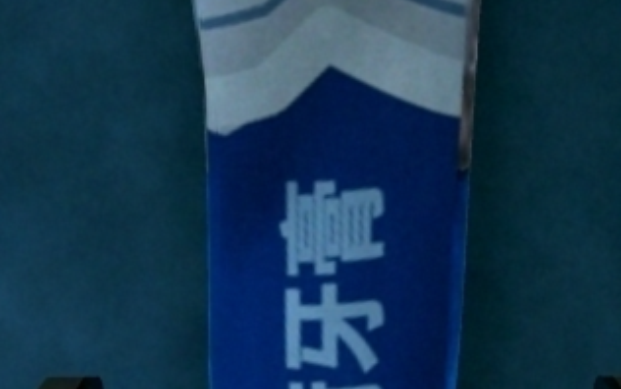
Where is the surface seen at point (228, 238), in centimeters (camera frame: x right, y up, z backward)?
(-1.3, -0.7, -17.6)

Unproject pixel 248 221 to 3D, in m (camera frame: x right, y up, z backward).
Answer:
(-0.010, -0.004, -0.173)

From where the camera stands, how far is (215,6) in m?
0.174

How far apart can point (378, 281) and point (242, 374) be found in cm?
2.7

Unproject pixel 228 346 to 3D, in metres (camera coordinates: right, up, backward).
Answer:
(-0.013, -0.025, -0.177)

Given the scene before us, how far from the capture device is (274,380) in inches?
6.79

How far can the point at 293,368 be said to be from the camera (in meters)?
0.171

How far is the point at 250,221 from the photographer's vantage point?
0.567 feet

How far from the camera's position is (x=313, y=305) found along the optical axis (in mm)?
170

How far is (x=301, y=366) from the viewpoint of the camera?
17.1 centimetres

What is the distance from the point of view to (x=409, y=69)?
0.171 metres

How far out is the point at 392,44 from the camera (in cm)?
17.0

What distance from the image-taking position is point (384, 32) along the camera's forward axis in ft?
0.557

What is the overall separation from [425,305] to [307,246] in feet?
0.070

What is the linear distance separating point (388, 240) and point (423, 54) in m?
0.029

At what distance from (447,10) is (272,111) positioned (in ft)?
0.103
